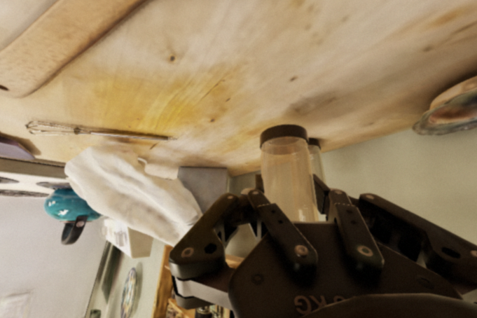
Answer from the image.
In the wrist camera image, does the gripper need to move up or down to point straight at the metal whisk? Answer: Up
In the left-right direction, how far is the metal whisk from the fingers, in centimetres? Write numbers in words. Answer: Left by twenty-four centimetres
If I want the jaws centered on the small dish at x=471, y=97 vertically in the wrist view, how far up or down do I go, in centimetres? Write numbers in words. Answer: Up by eight centimetres
